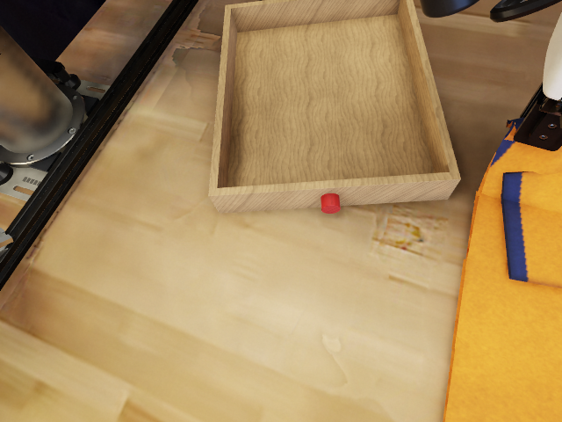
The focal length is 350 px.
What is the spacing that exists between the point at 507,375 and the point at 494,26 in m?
0.401

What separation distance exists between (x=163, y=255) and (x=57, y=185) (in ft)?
0.494

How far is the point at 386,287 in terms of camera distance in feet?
1.036

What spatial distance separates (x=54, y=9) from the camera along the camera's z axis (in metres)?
0.840

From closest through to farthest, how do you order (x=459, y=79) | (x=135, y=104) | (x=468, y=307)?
(x=468, y=307)
(x=459, y=79)
(x=135, y=104)

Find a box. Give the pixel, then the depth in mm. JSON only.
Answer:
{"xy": [349, 95], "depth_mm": 409}

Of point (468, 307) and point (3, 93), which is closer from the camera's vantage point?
point (468, 307)

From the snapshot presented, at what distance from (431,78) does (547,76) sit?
165 mm

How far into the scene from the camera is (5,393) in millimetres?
316

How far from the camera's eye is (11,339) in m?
0.336

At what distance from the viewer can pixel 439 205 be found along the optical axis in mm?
343

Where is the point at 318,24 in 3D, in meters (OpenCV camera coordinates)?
(0.050, -0.248, 0.468)

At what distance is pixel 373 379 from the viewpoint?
286mm

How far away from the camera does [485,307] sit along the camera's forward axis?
0.953 ft

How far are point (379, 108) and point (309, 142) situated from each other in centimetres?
9.0

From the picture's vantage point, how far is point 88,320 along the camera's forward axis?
0.335 metres

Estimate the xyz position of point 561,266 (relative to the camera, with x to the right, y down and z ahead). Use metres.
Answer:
(0.232, 0.046, 0.290)

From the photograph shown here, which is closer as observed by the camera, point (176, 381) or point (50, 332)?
point (176, 381)
